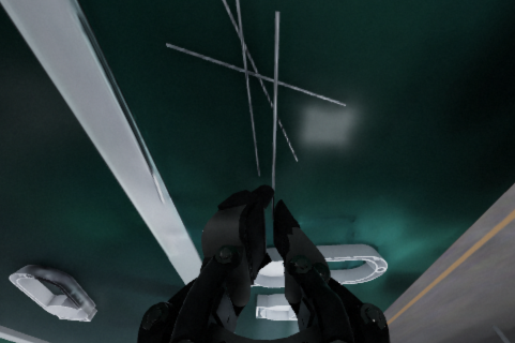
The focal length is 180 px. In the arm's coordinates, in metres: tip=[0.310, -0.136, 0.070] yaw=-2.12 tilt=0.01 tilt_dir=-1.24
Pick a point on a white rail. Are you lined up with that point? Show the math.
White rail: at (58, 43)
Spot straight below the gripper: (272, 182)
Gap right in the picture ≈ -0.112 m
Gap up in the picture ≈ 0.092 m
Picture right, in the arm's axes = (cos(yaw), sin(yaw)) = (cos(-2.12), sin(-2.12)) = (-0.522, -0.853)
Picture up, in the arm's axes = (-sin(yaw), cos(yaw)) = (0.853, -0.522)
Move = gap right · picture right + gap up · picture up = -0.112 · (-0.522, -0.853) + 0.092 · (0.853, -0.522) = (0.137, 0.048) m
Goal = tip + move = (0.310, -0.136) + (0.137, 0.048) = (0.447, -0.088) m
Distance to move = √(0.137² + 0.048²) = 0.145 m
Lined up (within 0.02 m)? 0.145 ≥ 0.02, so no
